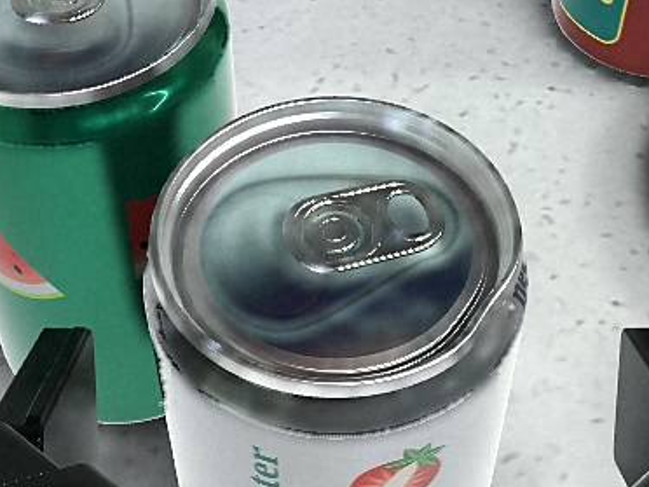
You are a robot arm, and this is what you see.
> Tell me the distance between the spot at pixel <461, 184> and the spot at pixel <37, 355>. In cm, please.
6.8 cm
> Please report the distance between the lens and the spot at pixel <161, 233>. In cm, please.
18.5 cm
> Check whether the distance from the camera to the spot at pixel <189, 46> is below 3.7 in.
No
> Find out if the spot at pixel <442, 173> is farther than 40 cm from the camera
No
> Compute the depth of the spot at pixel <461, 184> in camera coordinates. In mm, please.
195 mm
